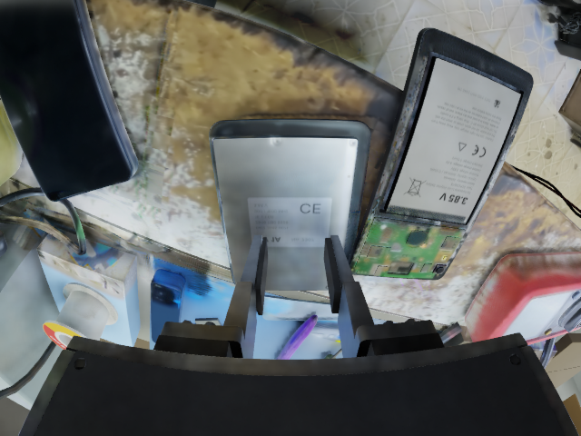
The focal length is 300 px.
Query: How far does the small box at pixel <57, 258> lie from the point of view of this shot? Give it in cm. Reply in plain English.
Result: It's about 16.2 centimetres away.
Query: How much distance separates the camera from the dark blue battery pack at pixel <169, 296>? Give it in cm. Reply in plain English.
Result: Depth: 19.7 centimetres.
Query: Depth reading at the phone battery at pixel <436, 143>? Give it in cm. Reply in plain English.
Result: Somewhere near 13.6 centimetres.
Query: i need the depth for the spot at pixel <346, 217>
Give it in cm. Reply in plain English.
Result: Around 16.7 centimetres.
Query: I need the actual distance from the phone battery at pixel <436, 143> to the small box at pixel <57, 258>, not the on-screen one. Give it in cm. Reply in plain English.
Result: They're about 24.3 centimetres apart.
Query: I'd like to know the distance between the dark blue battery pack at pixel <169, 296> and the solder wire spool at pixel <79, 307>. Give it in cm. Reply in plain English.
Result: I get 6.8 centimetres.
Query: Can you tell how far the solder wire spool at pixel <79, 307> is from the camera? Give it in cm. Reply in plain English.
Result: It's roughly 16.9 centimetres from the lens.
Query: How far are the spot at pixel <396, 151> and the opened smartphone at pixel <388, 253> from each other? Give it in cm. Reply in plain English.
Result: The distance is about 6.7 centimetres.
